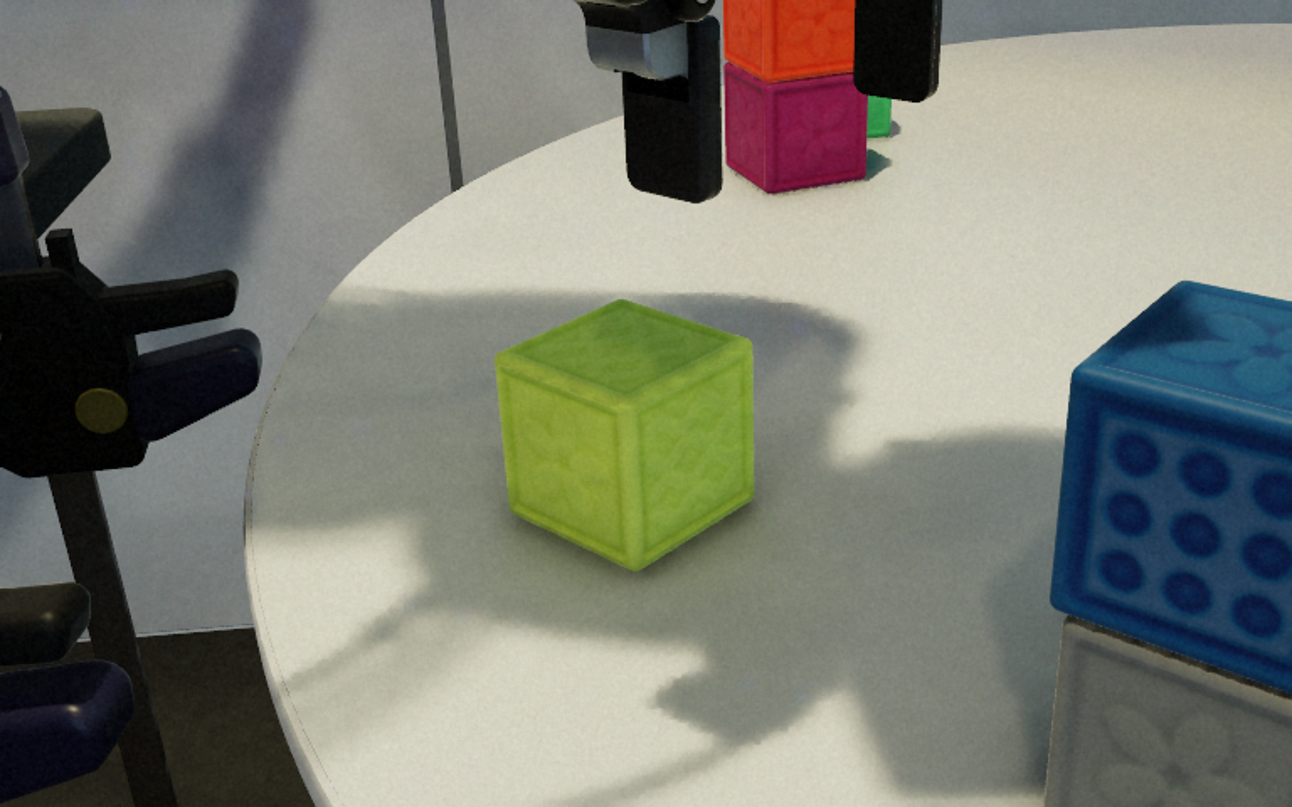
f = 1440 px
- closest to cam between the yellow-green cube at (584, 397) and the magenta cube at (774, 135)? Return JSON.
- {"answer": "yellow-green cube"}
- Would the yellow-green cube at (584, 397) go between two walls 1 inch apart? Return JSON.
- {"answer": false}
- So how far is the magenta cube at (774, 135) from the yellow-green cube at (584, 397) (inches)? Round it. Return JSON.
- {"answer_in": 13}
